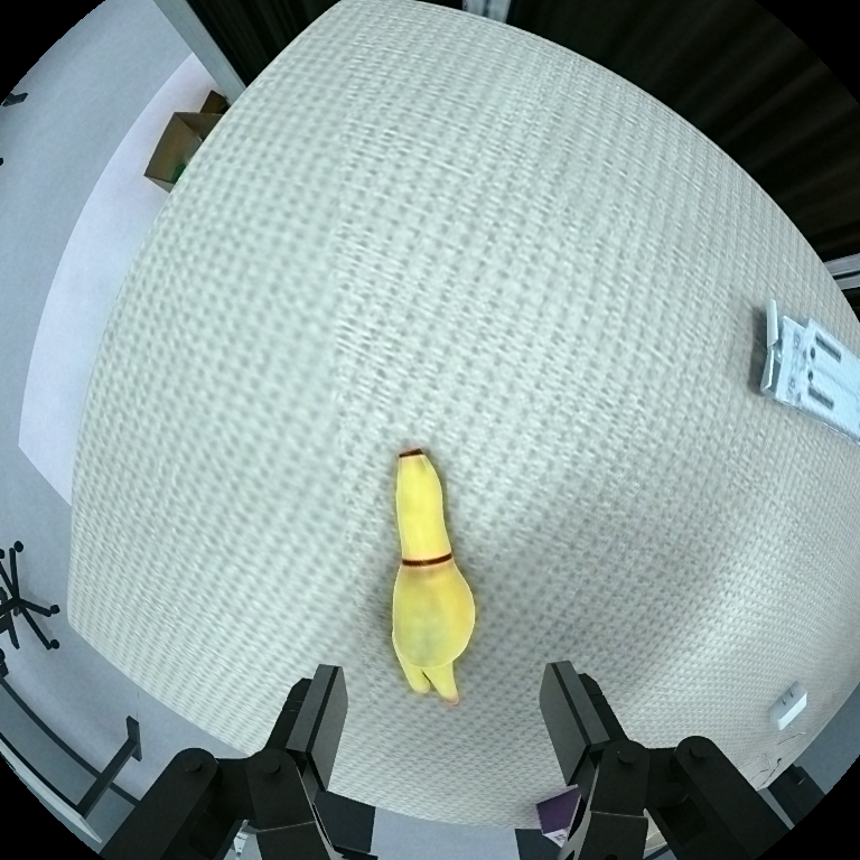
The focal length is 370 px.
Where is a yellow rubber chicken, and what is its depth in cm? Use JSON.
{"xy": [418, 627], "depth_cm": 14.8}
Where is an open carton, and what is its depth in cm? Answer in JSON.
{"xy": [185, 138], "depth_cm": 58.7}
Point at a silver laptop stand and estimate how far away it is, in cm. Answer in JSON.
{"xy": [809, 364], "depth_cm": 15.0}
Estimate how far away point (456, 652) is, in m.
0.154
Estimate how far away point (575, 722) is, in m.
0.069
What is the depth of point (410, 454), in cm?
16.0
